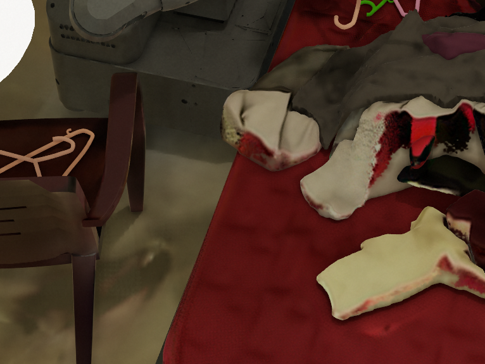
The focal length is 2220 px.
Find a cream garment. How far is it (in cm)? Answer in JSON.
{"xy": [440, 259], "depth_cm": 427.8}
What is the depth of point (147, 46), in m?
5.056
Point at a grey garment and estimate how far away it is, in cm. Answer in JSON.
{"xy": [398, 59], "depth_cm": 452.2}
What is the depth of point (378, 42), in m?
4.662
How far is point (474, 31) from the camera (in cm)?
452.5
